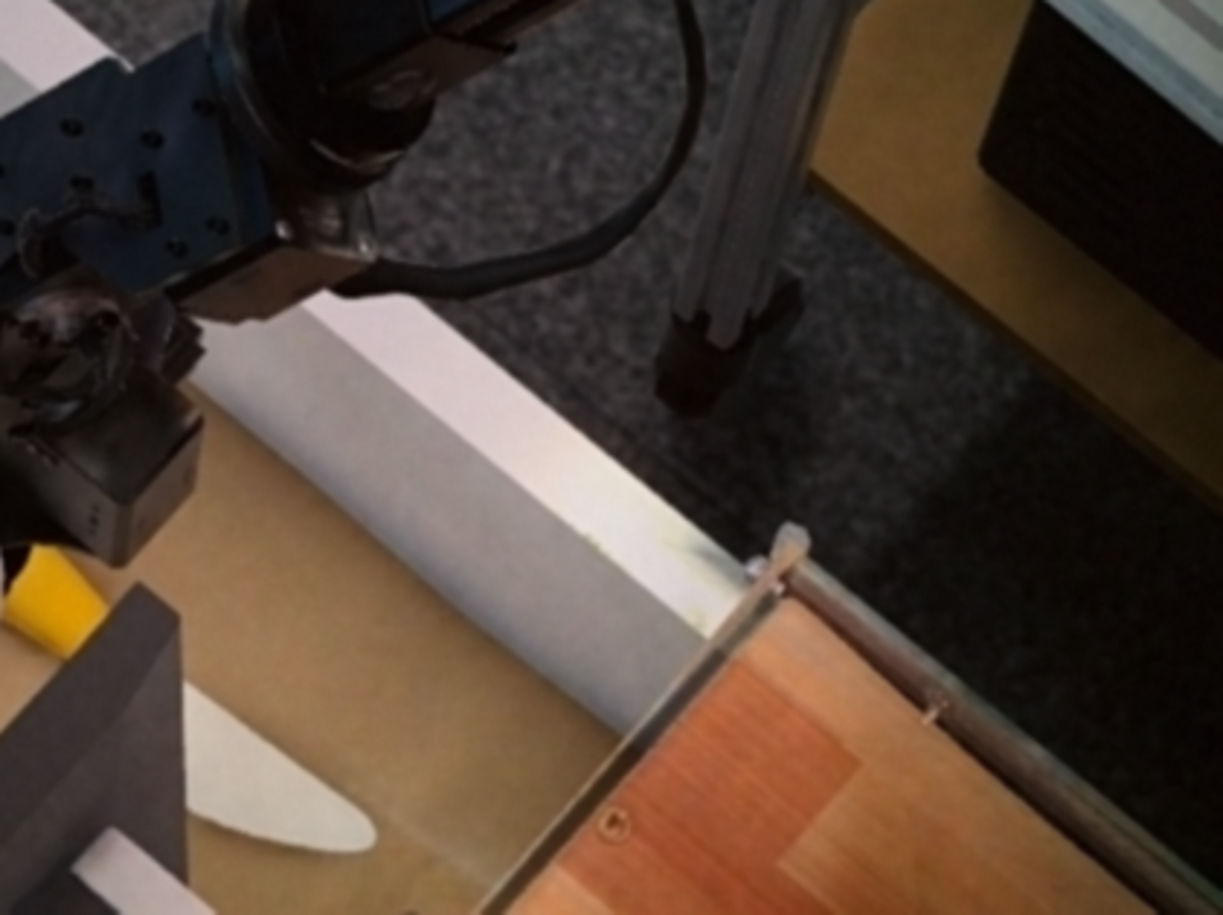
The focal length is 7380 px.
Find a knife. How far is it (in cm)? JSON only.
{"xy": [236, 774], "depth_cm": 163.8}
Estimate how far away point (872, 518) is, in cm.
211.9
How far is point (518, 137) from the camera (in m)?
2.155
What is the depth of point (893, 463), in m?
2.126
